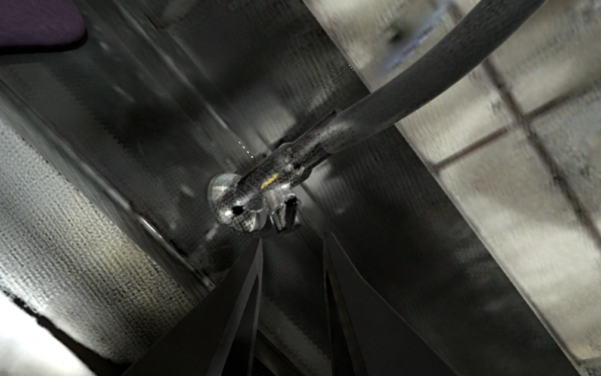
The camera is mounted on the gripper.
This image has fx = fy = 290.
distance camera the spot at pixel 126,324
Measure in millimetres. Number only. 207
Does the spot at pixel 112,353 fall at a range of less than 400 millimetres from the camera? yes
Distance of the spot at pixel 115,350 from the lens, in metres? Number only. 0.207
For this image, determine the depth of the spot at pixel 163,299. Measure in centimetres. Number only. 18.8
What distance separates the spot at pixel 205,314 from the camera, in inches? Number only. 2.9
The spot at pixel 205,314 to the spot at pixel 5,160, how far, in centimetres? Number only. 17.9
